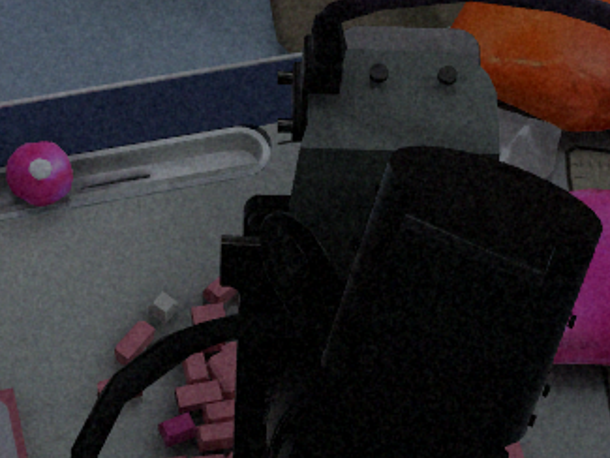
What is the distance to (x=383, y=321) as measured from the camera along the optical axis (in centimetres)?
46.5

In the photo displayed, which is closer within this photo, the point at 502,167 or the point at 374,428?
the point at 374,428

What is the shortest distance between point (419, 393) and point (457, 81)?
5.31 inches

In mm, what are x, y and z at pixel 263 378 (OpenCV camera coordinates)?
(-13, 45, 600)

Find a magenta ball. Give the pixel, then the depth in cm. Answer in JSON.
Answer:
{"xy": [27, 173], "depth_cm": 77.3}

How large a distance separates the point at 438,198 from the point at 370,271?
2.7cm

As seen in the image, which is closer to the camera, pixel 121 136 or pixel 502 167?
pixel 502 167

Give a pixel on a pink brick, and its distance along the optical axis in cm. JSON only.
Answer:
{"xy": [186, 396], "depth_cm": 74.1}

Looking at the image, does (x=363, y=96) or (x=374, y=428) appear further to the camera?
(x=363, y=96)

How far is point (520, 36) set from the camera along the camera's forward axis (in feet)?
2.690

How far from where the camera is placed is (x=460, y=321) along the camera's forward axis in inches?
18.15

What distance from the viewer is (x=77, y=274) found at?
77.2 cm

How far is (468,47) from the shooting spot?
58.5 cm

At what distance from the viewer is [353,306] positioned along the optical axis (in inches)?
19.50

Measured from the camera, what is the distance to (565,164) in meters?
0.821

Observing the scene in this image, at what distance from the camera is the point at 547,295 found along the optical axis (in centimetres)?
48.0

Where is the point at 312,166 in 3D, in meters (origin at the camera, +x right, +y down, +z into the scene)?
(0.002, -0.018, 0.565)

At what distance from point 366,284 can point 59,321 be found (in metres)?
0.292

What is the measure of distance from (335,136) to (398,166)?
0.242ft
